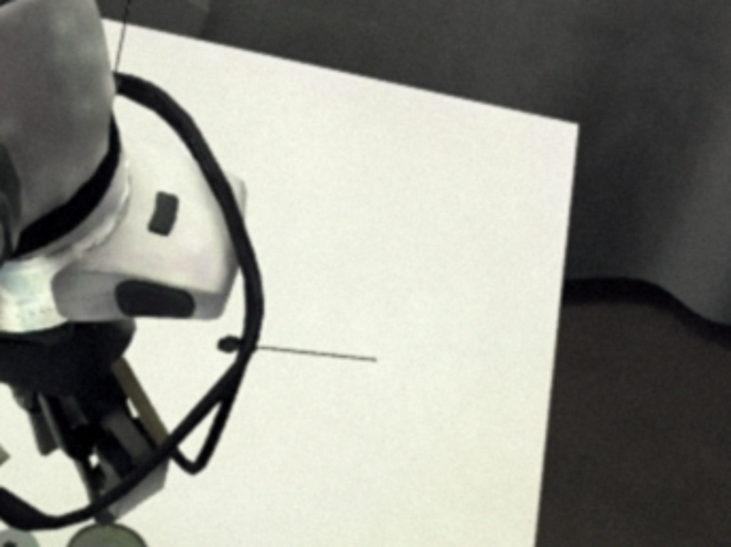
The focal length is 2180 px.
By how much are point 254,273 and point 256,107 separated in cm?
62.0

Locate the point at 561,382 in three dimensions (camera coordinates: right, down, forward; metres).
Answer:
(0.215, 0.119, 2.384)

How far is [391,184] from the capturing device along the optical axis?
143.3 cm

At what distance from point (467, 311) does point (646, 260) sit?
3.565 feet

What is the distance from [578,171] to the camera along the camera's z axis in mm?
2291

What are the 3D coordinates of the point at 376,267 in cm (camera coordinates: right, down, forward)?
(0.7, -0.4, 137.8)

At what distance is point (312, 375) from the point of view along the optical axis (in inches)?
51.45

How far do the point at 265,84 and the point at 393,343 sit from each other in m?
0.24

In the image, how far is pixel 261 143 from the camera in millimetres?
1440

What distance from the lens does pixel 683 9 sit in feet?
7.04

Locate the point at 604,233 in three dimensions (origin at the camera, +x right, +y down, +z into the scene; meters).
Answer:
(0.261, -0.044, 2.378)

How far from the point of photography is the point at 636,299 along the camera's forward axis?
2492 mm

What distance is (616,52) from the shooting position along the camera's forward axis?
7.118 feet

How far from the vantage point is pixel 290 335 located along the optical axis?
1326 millimetres

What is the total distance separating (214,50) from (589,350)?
1020 millimetres

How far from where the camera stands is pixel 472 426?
1.30m
